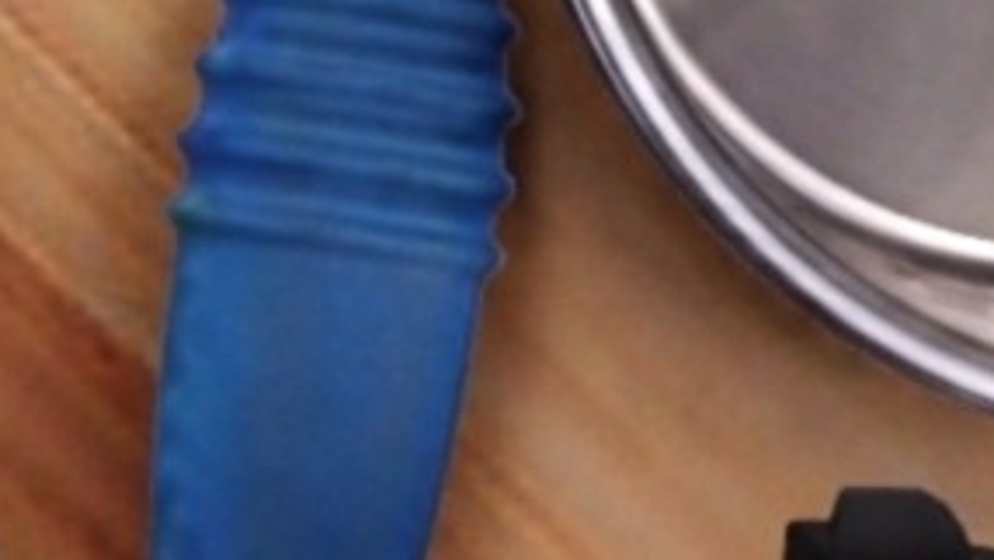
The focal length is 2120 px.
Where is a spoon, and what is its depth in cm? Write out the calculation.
Location: (377, 200)
Edge pixels: (163, 340), (465, 386)
Size in the image = sqrt((465 - 163)^2 + (386 - 340)^2) = 305 px
True size ≈ 2.2 cm
Depth = focal length * true size / size in the image = 2120 * 2.2 / 305 = 15.3 cm
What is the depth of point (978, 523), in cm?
17.1
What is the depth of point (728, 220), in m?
0.139
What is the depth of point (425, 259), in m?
0.152
